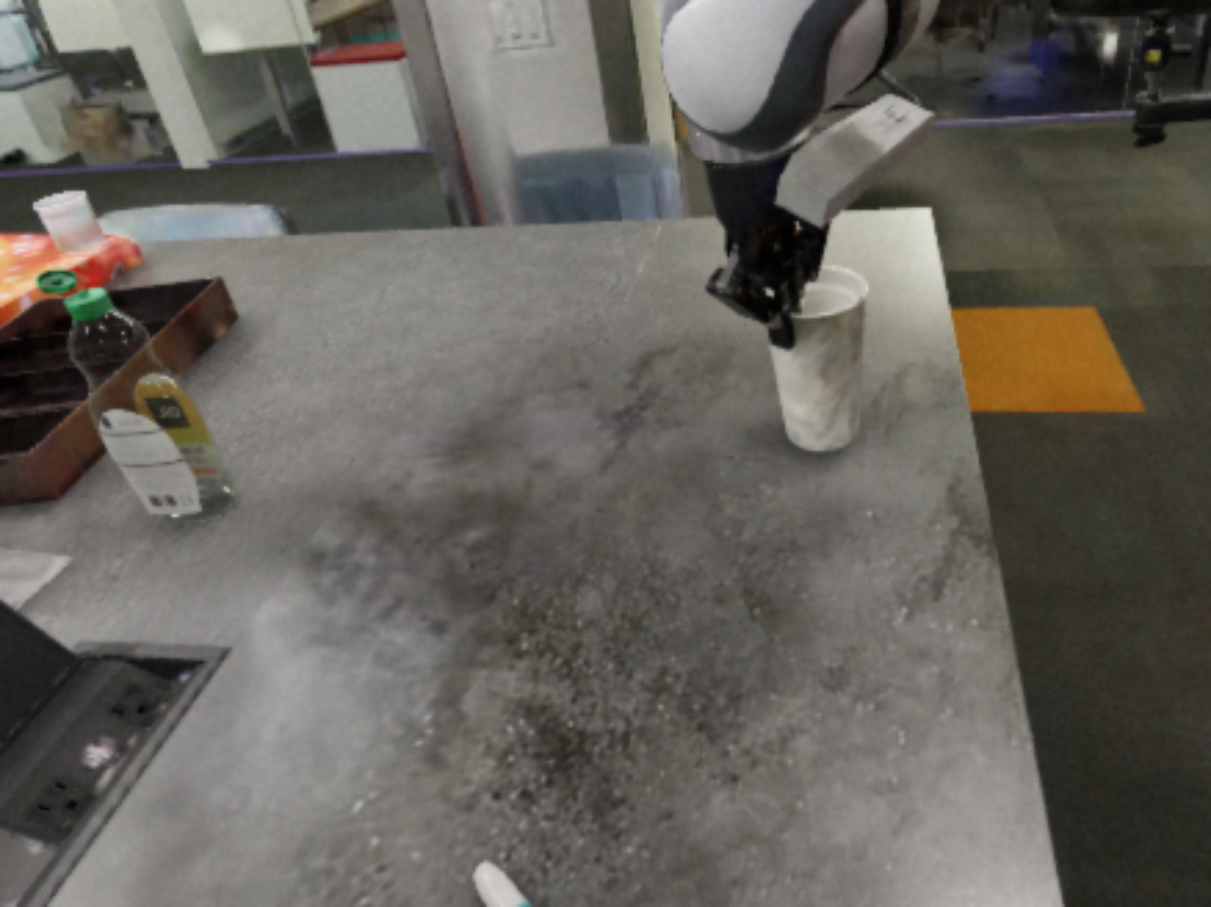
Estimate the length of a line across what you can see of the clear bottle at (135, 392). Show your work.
True size ≈ 22.3 cm
Edges: (84, 290), (200, 522)
Size in pixels = √((200 − 84)² + (522 − 290)²) = 259 px
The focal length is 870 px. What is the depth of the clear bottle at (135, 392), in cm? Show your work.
Distance = focal length × true size ÷ size in pixels = 870 × 22.3 ÷ 259 = 74.9 cm
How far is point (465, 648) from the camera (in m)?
0.63
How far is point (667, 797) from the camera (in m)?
0.51
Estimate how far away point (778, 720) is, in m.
0.55
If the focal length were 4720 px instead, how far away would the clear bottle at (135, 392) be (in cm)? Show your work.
Distance = focal length × true size ÷ size in pixels = 4720 × 22.3 ÷ 259 = 406.4 cm
